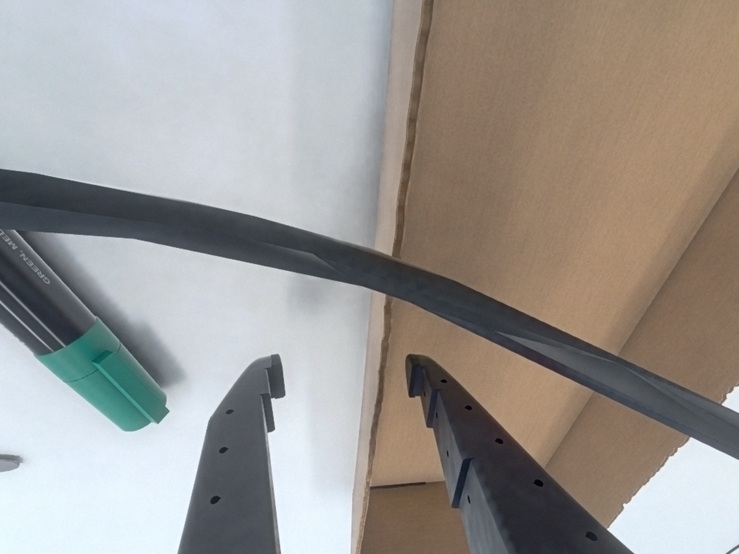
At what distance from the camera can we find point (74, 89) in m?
0.08

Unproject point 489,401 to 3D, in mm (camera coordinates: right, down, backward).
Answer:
(56, 58, -158)

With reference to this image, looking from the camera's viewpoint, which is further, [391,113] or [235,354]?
[235,354]

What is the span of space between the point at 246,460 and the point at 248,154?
2.91 inches

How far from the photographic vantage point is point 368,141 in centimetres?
9.3

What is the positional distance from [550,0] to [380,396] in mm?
102

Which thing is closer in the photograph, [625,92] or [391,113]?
[391,113]

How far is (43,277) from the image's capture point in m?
0.09

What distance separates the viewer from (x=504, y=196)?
0.340ft

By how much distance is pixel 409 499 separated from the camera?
182 millimetres

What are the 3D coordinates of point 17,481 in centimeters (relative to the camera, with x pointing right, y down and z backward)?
(-15.7, 9.1, -14.9)

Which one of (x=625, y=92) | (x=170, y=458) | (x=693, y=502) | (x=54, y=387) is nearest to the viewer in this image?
(x=625, y=92)

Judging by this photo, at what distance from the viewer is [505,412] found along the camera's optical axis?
0.541 feet

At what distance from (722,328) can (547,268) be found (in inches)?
2.30

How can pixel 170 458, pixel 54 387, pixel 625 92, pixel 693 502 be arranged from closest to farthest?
pixel 625 92, pixel 54 387, pixel 170 458, pixel 693 502

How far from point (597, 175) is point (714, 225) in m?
0.05

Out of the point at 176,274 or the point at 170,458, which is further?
the point at 170,458

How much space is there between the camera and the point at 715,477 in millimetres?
256

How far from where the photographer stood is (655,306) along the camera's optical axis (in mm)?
134

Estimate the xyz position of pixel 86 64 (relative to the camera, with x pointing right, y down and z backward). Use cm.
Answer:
(-6.4, -4.8, -7.6)

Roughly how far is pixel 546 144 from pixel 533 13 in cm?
3.2

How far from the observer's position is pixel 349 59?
3.25 inches

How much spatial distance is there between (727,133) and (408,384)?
0.401ft
